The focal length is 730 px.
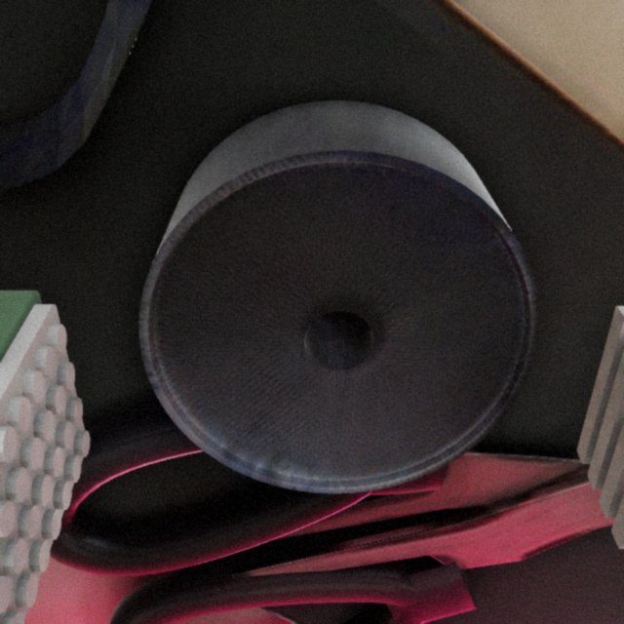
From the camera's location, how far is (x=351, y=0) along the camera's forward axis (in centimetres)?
9.5

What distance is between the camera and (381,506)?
132 millimetres

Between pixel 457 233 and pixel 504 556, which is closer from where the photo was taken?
pixel 457 233

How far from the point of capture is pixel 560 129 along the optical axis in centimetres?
10.3

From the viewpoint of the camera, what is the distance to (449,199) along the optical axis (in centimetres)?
8.5

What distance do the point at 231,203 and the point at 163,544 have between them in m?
0.074

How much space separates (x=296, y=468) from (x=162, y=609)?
0.181 ft

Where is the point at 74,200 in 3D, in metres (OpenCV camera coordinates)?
(-0.035, -0.016, 0.108)

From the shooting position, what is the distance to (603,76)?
0.334ft

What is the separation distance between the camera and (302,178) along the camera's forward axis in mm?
83

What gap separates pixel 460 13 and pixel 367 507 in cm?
8.4

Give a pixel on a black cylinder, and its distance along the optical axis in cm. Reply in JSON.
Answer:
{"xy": [365, 283], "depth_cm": 9.0}

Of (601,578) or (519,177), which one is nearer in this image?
(519,177)

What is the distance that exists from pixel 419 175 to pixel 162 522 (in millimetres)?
86

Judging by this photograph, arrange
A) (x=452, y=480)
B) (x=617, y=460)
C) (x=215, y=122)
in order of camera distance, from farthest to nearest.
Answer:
1. (x=452, y=480)
2. (x=215, y=122)
3. (x=617, y=460)

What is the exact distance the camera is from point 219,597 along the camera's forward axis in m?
0.137

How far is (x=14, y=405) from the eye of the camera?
68 millimetres

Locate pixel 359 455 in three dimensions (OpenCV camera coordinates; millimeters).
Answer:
(7, 20, 104)
